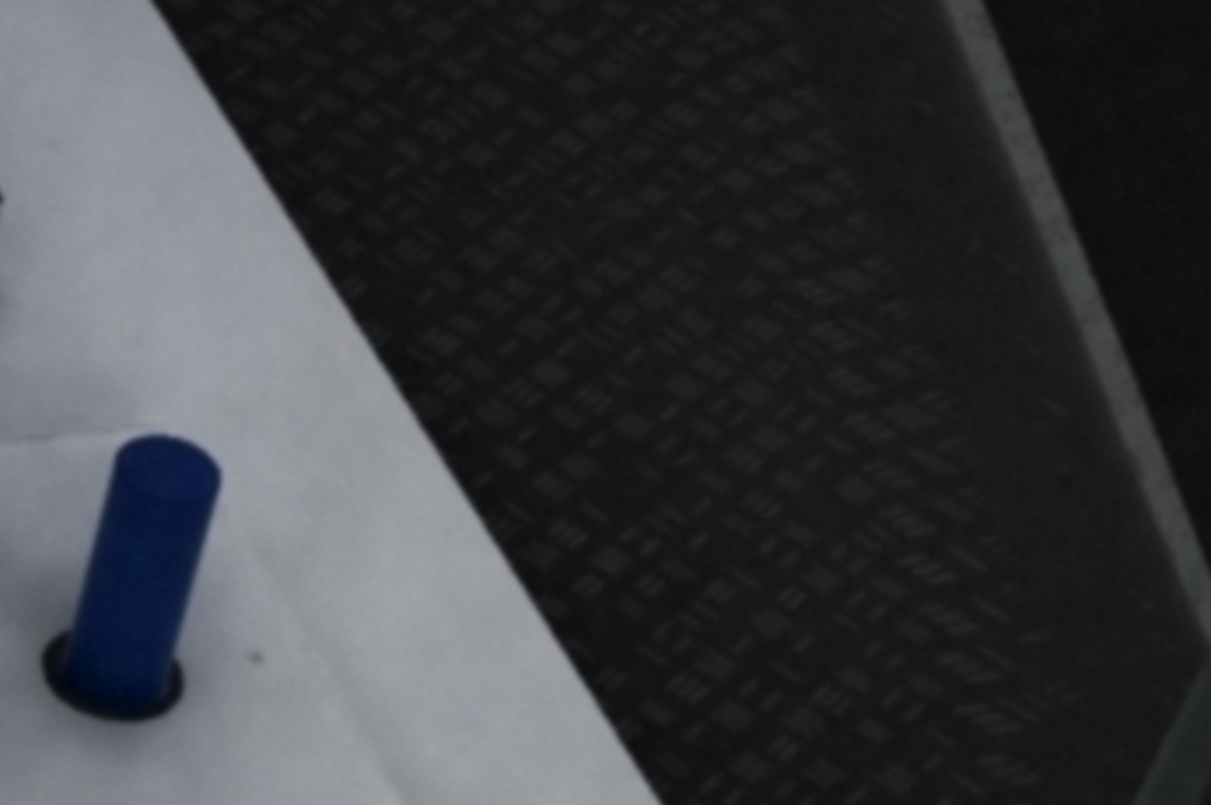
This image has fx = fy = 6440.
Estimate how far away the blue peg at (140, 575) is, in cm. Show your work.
Physical size ≈ 4.4 cm
Endpoints: (107, 706), (176, 437)
Size in pixels = √((176 - 107)² + (706 - 437)²) = 278 px
Distance = focal length · physical size / size in pixels = 6440 · 4.4 / 278 = 101.9 cm
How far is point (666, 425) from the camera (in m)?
1.074
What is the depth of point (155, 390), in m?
1.040
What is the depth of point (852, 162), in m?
1.147
